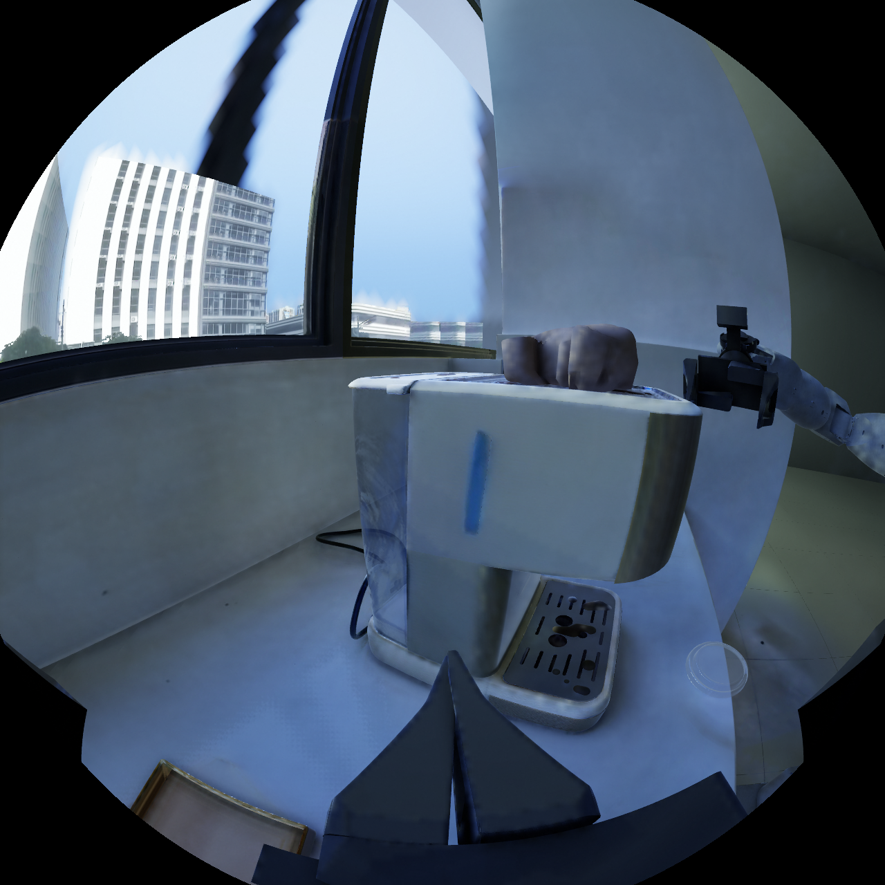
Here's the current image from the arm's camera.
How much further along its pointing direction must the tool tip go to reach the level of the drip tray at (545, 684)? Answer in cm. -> 10.3
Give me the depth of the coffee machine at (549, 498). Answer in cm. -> 17.9
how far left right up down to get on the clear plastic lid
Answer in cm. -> 28.9 to the right, 18.5 down
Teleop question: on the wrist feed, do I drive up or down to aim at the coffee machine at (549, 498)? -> up
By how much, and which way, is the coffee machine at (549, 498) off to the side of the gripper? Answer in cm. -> 5.7 to the right
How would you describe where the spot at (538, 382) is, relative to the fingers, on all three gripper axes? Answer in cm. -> 6.8 to the right, 10.1 up, 15.2 forward
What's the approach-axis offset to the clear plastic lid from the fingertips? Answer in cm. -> 8.3
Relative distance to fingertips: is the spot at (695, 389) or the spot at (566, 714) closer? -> spot at (566, 714)
